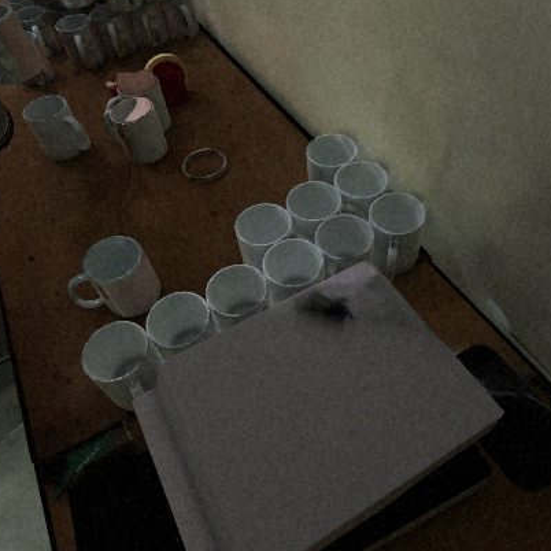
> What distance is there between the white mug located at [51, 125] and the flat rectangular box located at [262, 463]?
77.2 cm
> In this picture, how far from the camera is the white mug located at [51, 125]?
90.8 cm
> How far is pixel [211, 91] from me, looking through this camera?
107.0 cm
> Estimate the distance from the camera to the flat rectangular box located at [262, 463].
43.8 cm
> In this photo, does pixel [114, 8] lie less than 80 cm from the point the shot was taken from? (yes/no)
No
